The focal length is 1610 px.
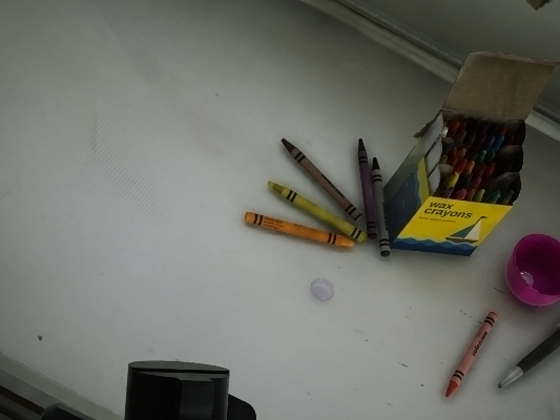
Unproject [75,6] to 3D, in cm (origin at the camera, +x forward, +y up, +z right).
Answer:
(134.6, 17.0, -17.1)

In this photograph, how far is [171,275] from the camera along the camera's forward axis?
4.096 ft

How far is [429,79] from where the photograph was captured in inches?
56.45

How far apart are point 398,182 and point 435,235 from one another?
53 mm

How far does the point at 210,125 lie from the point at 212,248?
0.380ft

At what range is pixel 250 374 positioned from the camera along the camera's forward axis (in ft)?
4.029

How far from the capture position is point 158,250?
4.120 feet

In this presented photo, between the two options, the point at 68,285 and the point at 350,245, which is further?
the point at 350,245

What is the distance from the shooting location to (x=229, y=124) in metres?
1.338

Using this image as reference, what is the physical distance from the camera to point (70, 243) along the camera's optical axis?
1.234 m

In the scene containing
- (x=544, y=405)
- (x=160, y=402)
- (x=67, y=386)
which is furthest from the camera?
(x=544, y=405)

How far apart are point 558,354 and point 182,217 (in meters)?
0.331

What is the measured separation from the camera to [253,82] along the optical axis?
1368mm

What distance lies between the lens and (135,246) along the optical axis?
125.1cm

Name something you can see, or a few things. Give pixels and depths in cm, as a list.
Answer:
- brown crayon (352, 213): 132.5 cm
- orange crayon (315, 235): 130.2 cm
- yellow crayon (290, 193): 131.3 cm
- purple crayon (367, 186): 134.3 cm
- pen (510, 377): 129.4 cm
- magenta container (550, 284): 135.8 cm

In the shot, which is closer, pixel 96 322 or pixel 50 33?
pixel 96 322

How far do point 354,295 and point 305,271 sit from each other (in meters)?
0.044

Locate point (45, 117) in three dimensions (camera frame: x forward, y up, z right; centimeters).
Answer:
(128.3, 7.4, -18.6)
